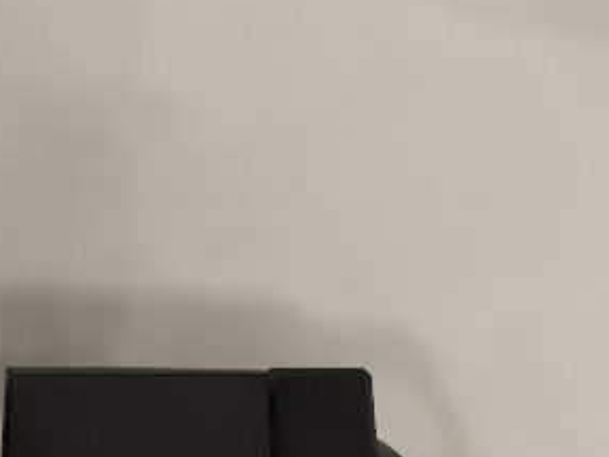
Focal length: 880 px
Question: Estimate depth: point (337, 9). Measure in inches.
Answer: 8.9 in

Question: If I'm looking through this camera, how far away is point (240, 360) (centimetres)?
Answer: 20.4 cm

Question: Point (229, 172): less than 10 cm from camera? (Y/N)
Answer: N

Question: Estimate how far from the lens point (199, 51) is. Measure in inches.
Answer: 8.6 in

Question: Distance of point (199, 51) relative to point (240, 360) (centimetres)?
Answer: 7.6 cm

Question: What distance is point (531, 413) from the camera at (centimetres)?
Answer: 21.4 cm

